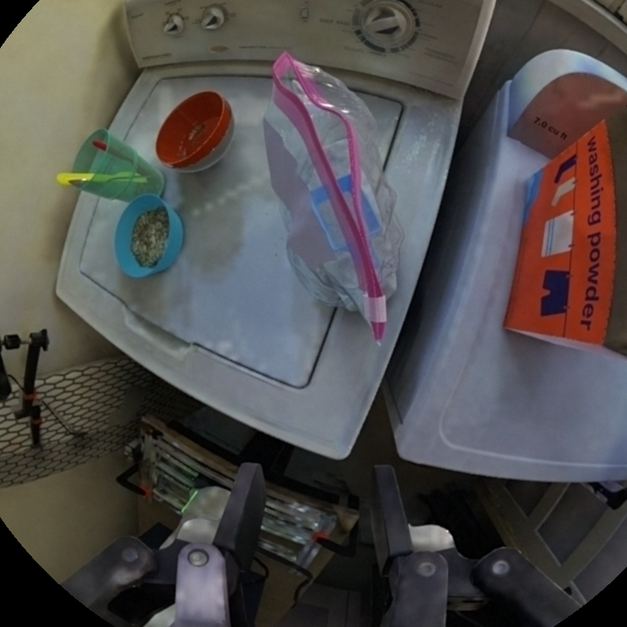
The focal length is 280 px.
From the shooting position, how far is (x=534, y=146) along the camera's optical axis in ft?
0.902

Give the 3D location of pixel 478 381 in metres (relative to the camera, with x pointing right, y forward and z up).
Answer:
(0.218, 0.324, -0.096)

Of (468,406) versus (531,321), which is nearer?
(531,321)

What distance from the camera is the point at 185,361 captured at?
392mm

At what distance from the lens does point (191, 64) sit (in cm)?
36.0

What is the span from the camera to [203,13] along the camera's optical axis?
243 millimetres

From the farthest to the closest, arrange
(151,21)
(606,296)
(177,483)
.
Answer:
(177,483), (151,21), (606,296)

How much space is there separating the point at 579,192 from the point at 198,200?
1.580ft

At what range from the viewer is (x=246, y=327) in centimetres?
36.7

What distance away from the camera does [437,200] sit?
1.033 feet

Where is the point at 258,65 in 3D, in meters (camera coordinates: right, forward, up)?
(-0.105, 0.339, 0.416)

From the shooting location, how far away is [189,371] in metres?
0.392

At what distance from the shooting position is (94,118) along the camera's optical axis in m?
0.392

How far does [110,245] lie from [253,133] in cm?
31.8

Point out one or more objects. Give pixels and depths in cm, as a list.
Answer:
- large washer dial (377, 31): 21.7 cm
- orange bowl (196, 112): 31.7 cm
- orange box (584, 253): 16.8 cm
- clear plastic bag (303, 174): 15.2 cm
- blue plastic bowl (125, 226): 35.3 cm
- green plastic cup (113, 165): 25.5 cm

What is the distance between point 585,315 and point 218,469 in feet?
2.446

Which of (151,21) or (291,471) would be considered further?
(291,471)

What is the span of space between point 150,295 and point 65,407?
1.701 feet
